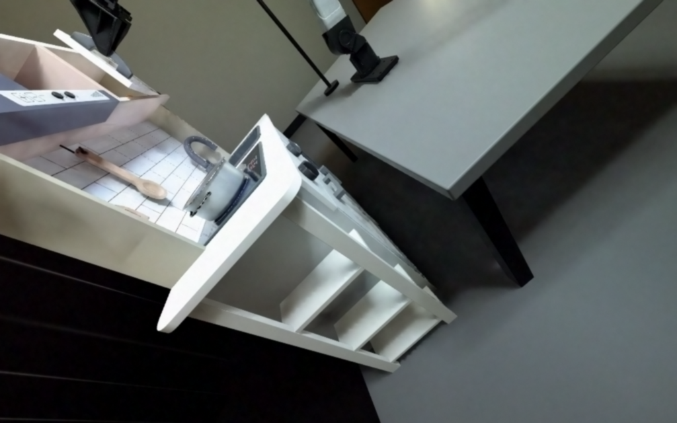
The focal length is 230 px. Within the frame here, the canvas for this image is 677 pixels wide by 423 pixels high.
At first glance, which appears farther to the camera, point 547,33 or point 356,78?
point 356,78

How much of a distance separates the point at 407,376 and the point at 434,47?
0.77 m

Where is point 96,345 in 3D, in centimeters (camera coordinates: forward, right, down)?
(80.5, -85.9, 47.6)

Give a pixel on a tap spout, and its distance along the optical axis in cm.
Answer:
(195, 159), 70.2 cm

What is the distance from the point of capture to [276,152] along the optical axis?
40.0 cm

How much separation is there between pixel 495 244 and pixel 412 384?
16.15 inches

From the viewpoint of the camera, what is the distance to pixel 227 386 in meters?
1.02

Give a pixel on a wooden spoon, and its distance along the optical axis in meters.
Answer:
(151, 190), 0.463 meters

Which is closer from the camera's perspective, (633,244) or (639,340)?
(639,340)

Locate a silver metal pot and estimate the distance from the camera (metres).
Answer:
(224, 190), 0.384 metres

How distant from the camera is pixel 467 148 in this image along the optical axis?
26.9 cm

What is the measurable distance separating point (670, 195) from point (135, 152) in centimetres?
115.4

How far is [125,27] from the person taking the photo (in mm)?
475

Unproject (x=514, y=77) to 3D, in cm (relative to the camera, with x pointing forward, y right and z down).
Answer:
(28.0, 21.6, -16.5)

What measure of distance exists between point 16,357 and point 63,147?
79.8 cm

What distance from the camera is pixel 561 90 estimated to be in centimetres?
24.3

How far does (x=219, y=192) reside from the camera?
38.0 cm

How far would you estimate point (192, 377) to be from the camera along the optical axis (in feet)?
3.21

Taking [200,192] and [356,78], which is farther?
[356,78]

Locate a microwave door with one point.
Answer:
[76, 40]

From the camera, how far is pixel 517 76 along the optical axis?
276 millimetres
